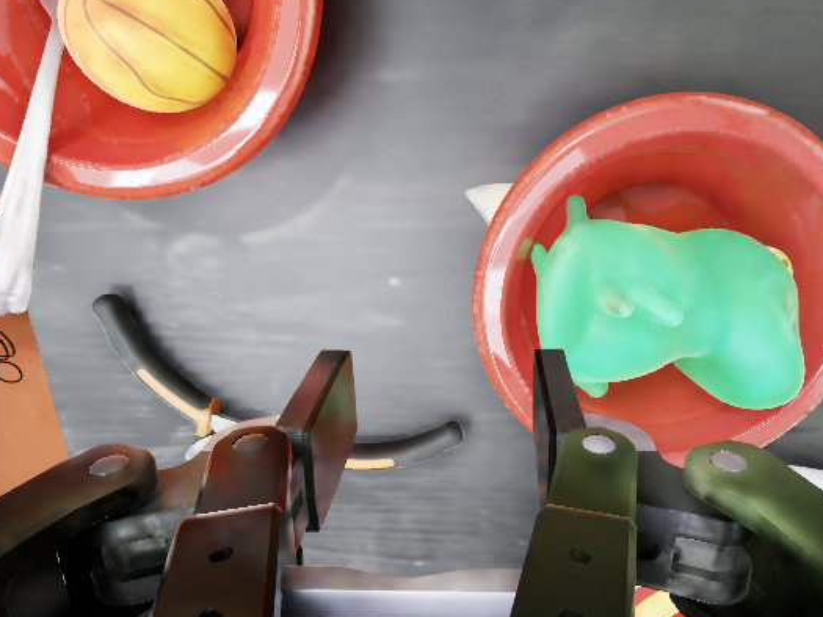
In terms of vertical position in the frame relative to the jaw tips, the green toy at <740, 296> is further up.
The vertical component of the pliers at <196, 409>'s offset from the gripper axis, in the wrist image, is 0.093 meters down.
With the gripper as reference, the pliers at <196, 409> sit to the left.
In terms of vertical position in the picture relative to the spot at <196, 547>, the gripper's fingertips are further up.
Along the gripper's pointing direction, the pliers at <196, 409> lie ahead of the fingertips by 0.159 meters.
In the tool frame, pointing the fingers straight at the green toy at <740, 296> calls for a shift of 0.116 meters right and 0.014 meters down.
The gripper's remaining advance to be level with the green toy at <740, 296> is 0.109 meters.
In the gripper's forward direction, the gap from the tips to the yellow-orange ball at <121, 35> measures 0.112 meters.
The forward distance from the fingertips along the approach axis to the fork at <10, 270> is 0.095 meters.
